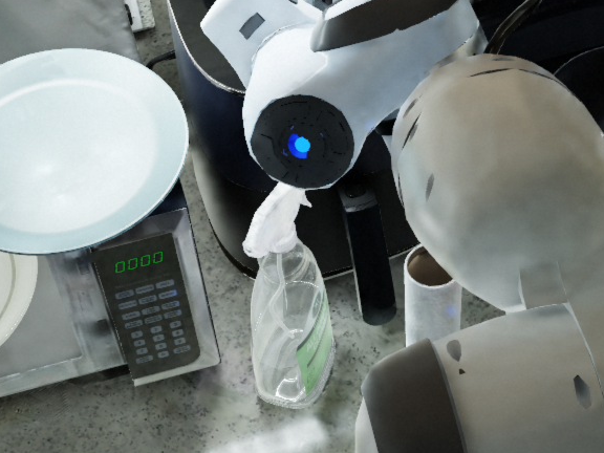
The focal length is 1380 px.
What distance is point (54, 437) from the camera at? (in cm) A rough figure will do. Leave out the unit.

139

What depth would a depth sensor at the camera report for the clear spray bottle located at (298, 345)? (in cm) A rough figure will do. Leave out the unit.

130

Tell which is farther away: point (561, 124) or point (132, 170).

point (132, 170)

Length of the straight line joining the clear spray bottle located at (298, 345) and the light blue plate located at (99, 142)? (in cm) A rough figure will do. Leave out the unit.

27

